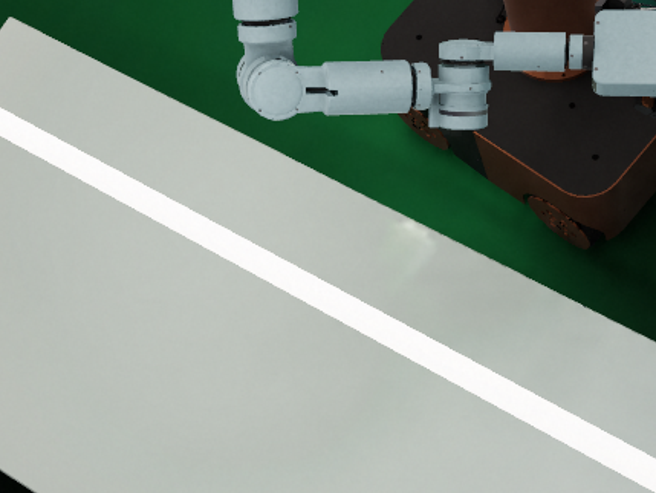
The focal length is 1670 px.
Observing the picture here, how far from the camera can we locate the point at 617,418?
227.5cm

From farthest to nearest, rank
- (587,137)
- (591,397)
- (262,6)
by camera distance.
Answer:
(587,137) → (591,397) → (262,6)

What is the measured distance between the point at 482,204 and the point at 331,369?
3.024ft

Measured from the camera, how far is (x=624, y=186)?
2947 millimetres

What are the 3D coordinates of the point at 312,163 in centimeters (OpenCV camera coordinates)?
(-3.1, -16.6, 333.9)

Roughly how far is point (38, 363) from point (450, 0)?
1088 mm

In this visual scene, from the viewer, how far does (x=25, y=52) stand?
2725 mm

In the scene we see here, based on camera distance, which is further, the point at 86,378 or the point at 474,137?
the point at 474,137

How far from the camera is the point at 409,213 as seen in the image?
10.685ft

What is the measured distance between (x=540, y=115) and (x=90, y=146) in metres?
0.831

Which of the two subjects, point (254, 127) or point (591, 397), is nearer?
point (591, 397)

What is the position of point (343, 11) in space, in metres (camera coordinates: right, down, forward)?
(0.032, -0.484, 3.449)

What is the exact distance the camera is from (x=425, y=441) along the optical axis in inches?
91.51

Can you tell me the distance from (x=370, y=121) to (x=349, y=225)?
901 mm

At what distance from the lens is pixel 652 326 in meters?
3.077

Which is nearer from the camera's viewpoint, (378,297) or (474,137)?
(378,297)

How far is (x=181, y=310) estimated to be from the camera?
2.486 meters

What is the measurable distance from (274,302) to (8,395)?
0.429 meters

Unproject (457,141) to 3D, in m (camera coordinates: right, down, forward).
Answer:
(0.242, -0.195, 3.127)

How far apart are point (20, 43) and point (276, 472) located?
868mm

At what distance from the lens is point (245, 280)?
8.133 feet

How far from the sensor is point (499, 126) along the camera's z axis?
117.62 inches

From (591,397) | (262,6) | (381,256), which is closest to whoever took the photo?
(262,6)
